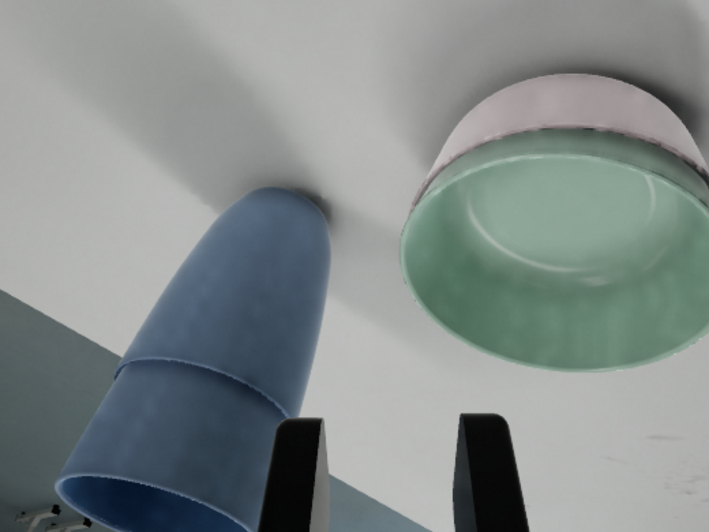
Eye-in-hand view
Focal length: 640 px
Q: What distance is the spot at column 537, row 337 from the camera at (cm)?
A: 27.5 centimetres
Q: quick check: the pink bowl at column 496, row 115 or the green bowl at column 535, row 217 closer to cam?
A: The pink bowl
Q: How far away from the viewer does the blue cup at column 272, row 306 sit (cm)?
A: 26.2 centimetres
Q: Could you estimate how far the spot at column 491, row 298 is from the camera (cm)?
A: 28.1 centimetres
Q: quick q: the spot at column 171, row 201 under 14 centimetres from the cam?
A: No
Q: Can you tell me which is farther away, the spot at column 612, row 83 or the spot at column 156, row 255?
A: The spot at column 156, row 255
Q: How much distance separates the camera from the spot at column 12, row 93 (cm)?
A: 31.1 centimetres
